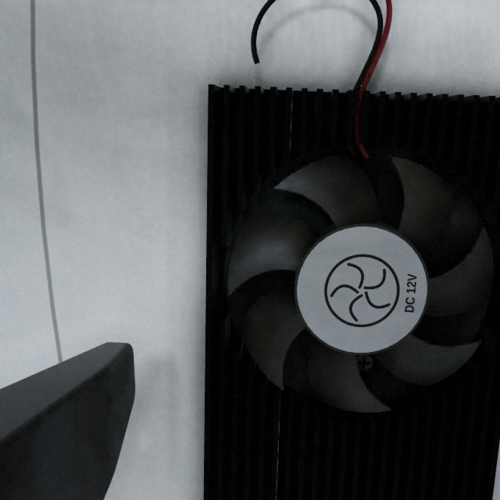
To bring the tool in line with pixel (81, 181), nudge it left.
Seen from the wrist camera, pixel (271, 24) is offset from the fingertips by 1.5 cm to the left.
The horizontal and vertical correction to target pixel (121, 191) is 4.3 cm to the left and 2.6 cm up.
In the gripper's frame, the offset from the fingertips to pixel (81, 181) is 5.1 cm to the left, 2.8 cm up and 2.6 cm forward.
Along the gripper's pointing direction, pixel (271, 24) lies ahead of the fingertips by 3.0 cm.
